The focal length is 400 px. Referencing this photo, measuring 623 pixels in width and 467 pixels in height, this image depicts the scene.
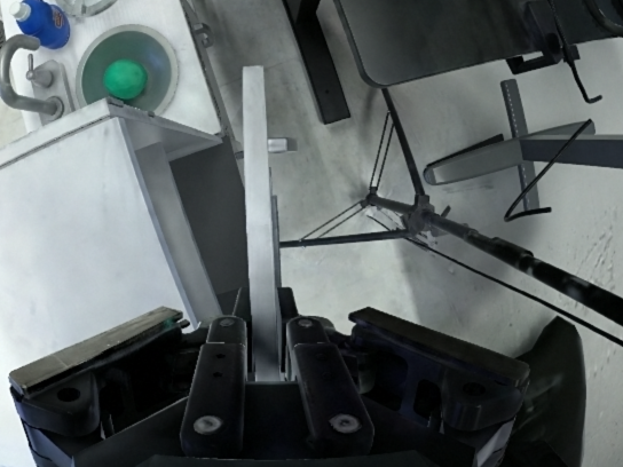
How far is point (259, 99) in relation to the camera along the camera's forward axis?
5.89 inches

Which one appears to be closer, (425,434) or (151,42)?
(425,434)

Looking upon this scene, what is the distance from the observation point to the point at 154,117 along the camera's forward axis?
0.785 ft

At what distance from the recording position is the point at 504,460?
3.184ft

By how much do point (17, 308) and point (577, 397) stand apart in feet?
4.84

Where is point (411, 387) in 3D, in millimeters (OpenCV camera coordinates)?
(30, 45, 108)

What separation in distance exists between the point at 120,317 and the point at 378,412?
0.15 m

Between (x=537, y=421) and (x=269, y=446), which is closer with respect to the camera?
(x=269, y=446)

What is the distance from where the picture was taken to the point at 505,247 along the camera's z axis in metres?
0.38

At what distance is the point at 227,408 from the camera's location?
0.242 ft

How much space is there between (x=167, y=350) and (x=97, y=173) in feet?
0.34

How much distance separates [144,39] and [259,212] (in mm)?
519

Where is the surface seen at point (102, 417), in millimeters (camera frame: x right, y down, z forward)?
(-50, 47, 82)

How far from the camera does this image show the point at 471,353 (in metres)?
0.10

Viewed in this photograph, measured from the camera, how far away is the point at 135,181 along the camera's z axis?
0.562 feet

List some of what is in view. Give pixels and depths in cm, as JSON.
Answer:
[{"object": "blue detergent bottle", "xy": [56, 24], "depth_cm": 42.3}, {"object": "faucet spout", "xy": [1, 64], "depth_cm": 32.8}]

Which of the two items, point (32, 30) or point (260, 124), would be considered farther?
point (32, 30)

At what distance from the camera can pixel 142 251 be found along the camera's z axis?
0.18 meters
